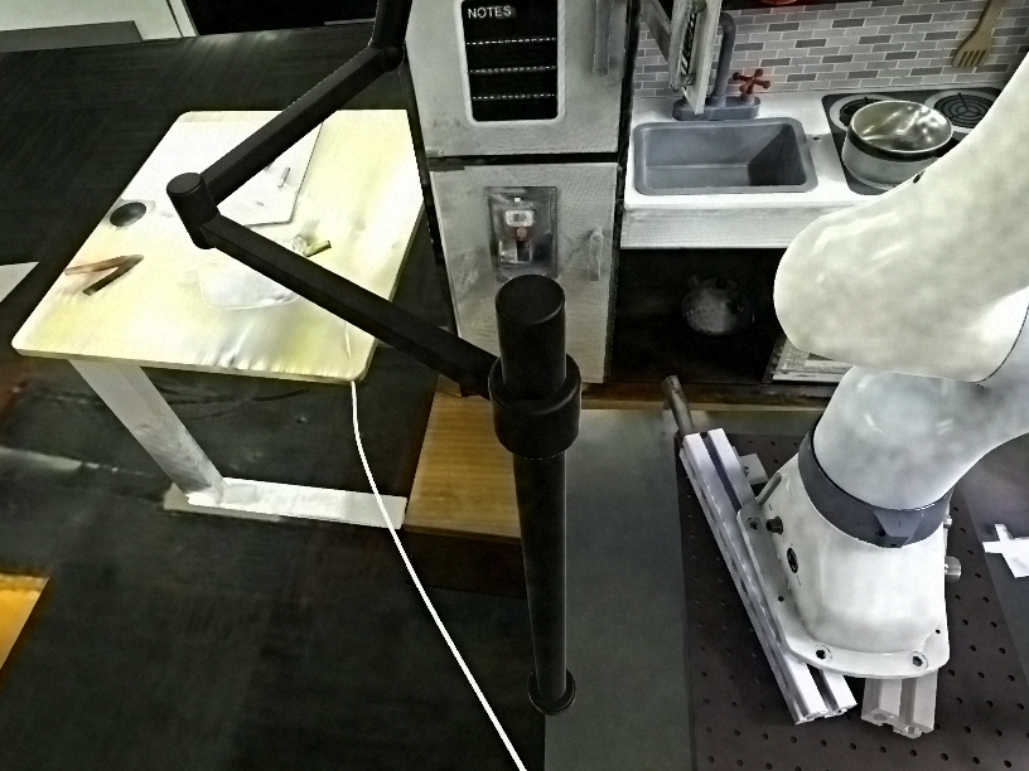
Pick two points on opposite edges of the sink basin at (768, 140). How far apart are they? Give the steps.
Physical size ≈ 25.5 cm
Opposite edges: (634, 159), (810, 154)
Apparent size = √((810 − 634)² + (159 − 154)²) = 176 px
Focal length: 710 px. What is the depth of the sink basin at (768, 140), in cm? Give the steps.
Depth = focal length × physical size / apparent size = 710 × 25.5 / 176 = 102.9 cm
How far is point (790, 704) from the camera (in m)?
0.67
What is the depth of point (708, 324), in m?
1.40
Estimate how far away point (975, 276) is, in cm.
38.9
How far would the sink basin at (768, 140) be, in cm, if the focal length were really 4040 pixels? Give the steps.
Depth = focal length × physical size / apparent size = 4040 × 25.5 / 176 = 585.3 cm
